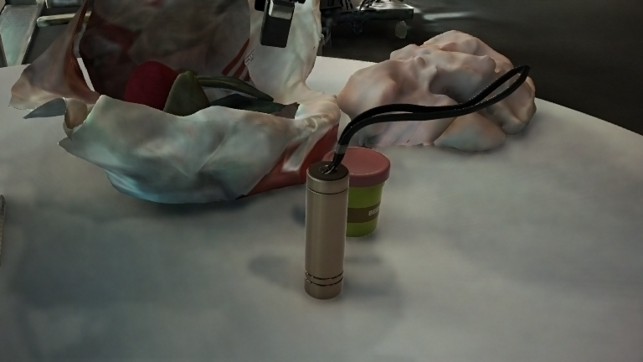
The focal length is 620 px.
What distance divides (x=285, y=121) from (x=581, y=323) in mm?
246

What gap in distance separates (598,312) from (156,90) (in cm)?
40.4

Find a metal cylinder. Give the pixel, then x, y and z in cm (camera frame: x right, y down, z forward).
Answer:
[323, 194], at (0.1, 0.8, 35.9)

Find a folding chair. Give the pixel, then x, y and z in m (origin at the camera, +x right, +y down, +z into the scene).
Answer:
(48, 19), at (-0.754, -0.445, 1.701)

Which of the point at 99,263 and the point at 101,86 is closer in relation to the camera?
the point at 99,263

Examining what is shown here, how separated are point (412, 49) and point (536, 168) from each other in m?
0.185

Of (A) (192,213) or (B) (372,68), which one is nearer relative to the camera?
(A) (192,213)

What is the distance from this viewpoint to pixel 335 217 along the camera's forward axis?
0.367m

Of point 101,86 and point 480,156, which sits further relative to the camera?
point 101,86

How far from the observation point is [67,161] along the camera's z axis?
556mm

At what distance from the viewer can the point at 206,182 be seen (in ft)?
1.569

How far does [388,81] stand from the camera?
0.591 meters

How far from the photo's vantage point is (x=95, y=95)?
1.871 ft

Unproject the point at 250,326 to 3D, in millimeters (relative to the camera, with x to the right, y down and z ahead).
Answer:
(-43, 88, 373)

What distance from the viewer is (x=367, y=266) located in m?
0.431

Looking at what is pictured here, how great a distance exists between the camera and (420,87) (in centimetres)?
61.2

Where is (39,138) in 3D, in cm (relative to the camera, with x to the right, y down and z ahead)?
(-27.2, -4.1, 59.6)

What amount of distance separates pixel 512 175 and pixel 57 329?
394 millimetres

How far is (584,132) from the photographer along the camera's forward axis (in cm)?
65.1
